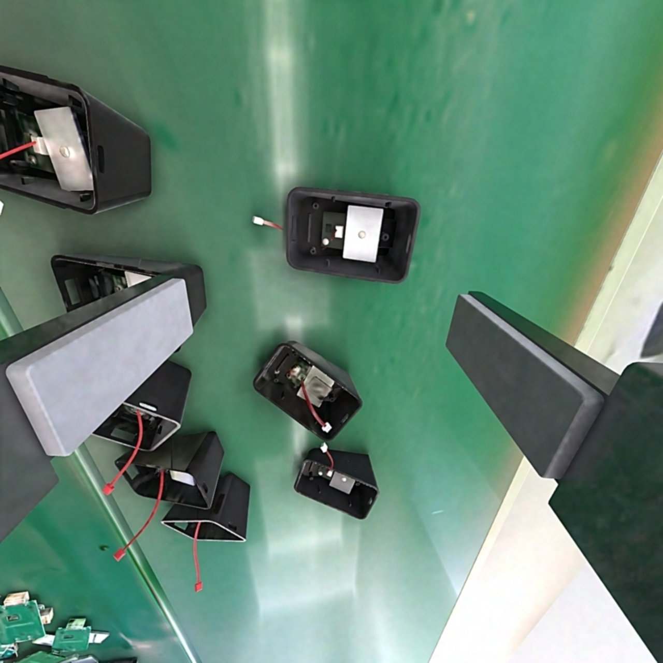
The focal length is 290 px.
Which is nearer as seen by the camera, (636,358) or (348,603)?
(636,358)

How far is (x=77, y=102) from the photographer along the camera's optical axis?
0.11m

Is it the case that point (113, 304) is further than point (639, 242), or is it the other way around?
point (639, 242)

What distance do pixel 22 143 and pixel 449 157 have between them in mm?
206

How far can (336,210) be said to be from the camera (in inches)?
6.48

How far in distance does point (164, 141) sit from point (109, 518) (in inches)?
10.85

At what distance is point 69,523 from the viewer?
8.94 inches

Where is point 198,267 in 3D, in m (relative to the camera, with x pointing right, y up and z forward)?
(-0.074, 0.036, 0.163)

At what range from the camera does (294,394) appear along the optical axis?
0.21 metres

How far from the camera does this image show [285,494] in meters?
0.27

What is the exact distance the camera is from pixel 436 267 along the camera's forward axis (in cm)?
19.6

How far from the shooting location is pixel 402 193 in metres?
0.17

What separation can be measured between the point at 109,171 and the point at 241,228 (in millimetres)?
61

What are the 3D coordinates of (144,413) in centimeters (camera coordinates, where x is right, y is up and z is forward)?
(-12.4, -5.4, 19.3)

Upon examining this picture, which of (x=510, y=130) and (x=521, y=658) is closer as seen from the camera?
(x=510, y=130)

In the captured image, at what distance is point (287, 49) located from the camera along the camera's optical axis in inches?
5.19

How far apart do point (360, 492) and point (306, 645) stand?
15.35 inches
